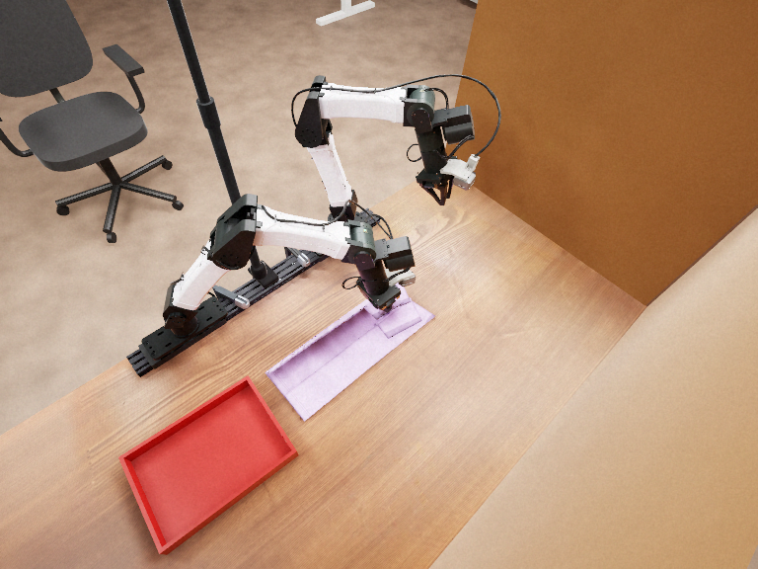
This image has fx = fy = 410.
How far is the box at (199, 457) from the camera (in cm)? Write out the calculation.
Real size ≈ 22.0 cm
Edges: (175, 420), (230, 506)
Apparent size = √((230 - 175)² + (506 - 420)²) = 102 px
Depth = focal length × real size / apparent size = 410 × 22.0 / 102 = 88.4 cm
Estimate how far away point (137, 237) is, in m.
2.182
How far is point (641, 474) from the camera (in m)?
0.302
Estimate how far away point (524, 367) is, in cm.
106.7
